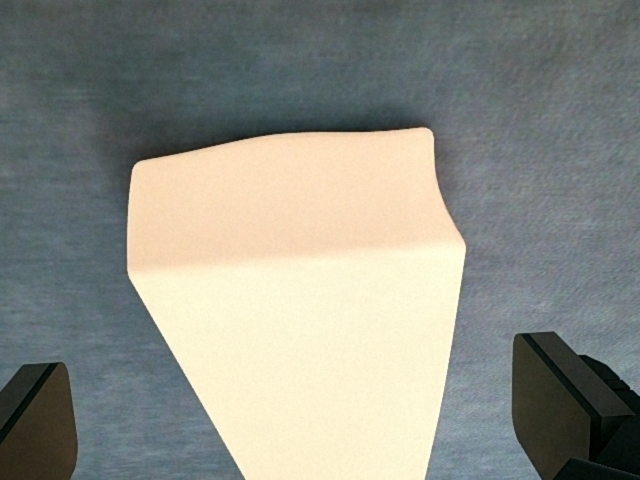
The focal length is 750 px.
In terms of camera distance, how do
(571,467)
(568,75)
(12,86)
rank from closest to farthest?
(571,467) < (12,86) < (568,75)

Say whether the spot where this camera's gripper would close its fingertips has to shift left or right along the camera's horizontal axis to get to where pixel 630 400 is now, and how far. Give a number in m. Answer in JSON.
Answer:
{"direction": "right", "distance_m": 0.055}

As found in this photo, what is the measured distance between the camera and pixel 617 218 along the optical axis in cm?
26.6

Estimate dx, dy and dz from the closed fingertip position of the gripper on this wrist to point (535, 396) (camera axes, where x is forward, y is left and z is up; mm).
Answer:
(-18, -43, 1)

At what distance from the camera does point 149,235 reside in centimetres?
18.6

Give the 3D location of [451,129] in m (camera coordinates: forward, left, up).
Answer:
(0.214, -0.037, 0.031)

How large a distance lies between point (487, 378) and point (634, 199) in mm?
146

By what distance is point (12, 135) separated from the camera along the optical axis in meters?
0.193

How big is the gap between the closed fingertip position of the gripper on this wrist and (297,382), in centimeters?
9.5

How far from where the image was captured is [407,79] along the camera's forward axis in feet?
0.640

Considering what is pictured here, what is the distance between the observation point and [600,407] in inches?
4.37

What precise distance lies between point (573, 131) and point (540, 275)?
3.35 inches

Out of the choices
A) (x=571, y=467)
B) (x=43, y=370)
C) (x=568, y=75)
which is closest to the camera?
(x=571, y=467)

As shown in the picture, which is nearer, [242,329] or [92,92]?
[92,92]

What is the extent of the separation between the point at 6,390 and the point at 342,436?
185 mm

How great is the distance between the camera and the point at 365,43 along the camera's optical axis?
0.183 metres

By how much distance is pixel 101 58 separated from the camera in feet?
0.577

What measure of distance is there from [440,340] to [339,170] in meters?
0.068

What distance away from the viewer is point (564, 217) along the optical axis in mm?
260

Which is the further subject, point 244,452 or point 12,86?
point 244,452

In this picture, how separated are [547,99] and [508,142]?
18 millimetres

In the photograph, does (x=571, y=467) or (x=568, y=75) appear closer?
(x=571, y=467)

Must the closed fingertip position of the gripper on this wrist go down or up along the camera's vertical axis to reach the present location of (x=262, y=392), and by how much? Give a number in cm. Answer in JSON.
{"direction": "down", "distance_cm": 2.2}

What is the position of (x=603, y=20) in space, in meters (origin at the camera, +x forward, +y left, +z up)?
(0.187, -0.071, 0.055)

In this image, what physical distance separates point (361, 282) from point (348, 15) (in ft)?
0.220

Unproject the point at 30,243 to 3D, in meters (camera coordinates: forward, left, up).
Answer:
(0.231, 0.089, -0.001)

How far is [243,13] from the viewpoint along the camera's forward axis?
0.171 m
